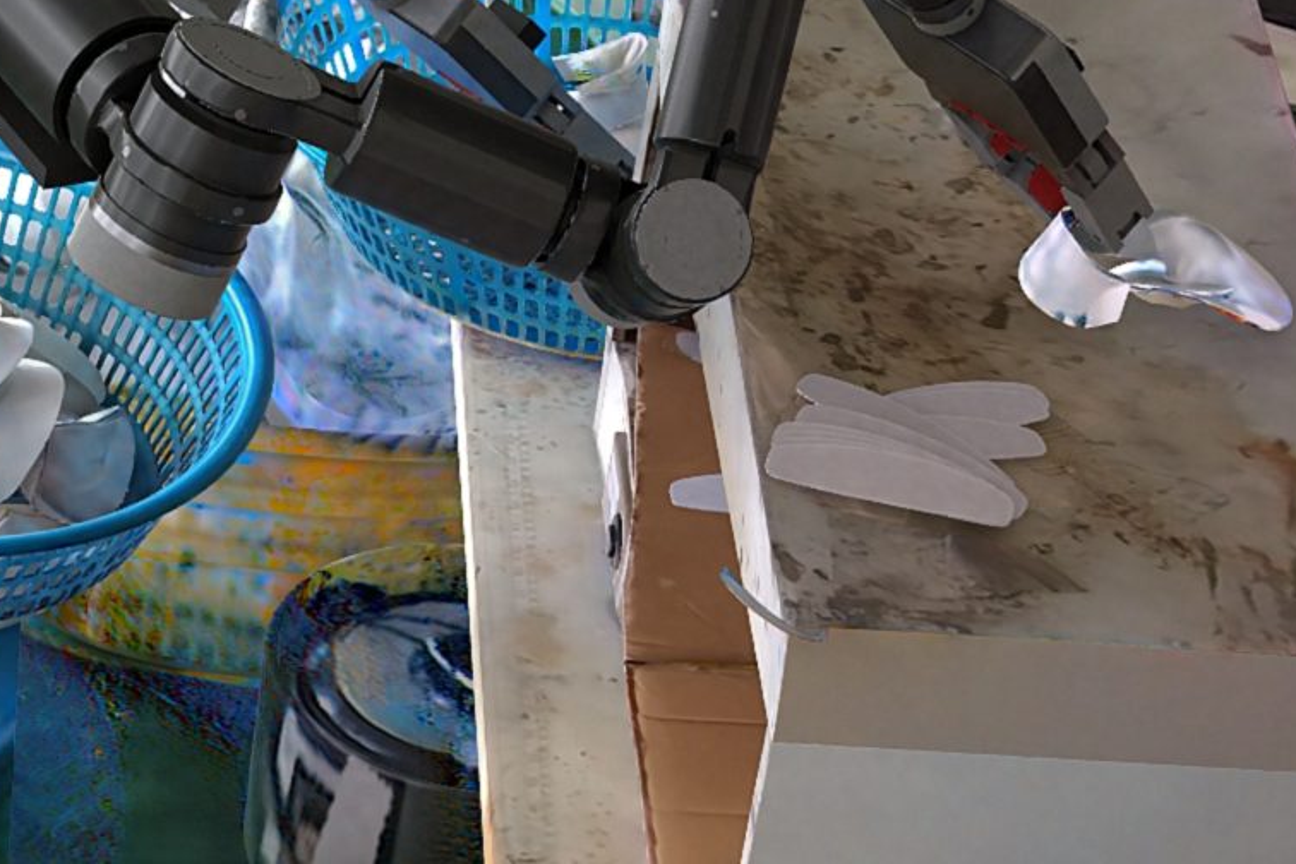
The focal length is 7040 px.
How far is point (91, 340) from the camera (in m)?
5.201
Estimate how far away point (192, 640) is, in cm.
570.8
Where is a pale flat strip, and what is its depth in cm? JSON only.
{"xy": [825, 391], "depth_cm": 422.3}
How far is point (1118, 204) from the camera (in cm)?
427.0
